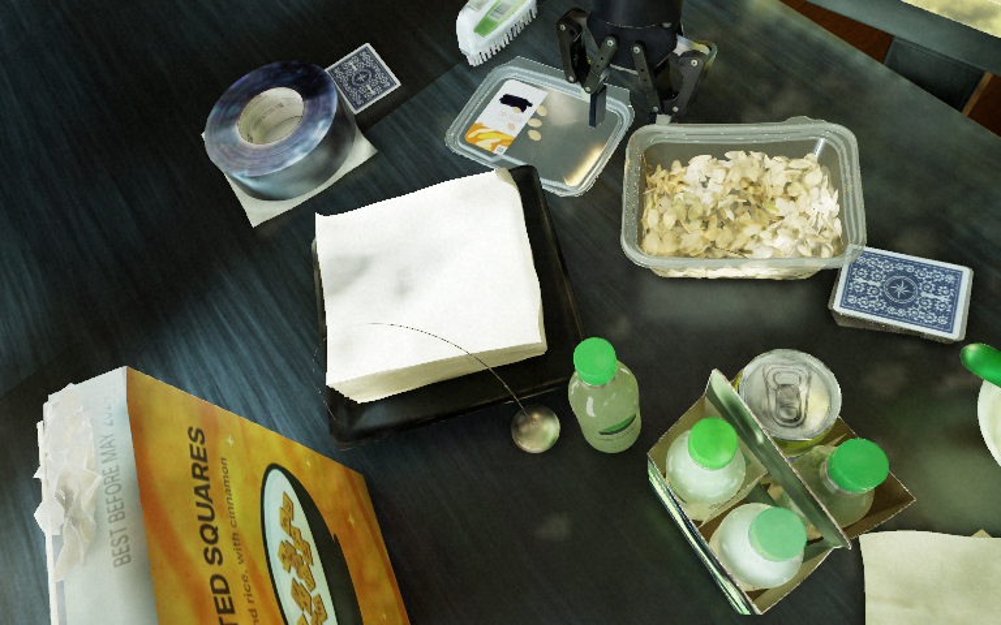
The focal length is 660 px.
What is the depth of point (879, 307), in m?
0.518
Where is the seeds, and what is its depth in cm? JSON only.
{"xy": [729, 235], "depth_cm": 53.6}
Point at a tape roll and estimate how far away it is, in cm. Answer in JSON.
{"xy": [319, 103], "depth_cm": 69.2}
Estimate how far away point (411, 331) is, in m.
0.519
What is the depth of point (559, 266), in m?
0.564
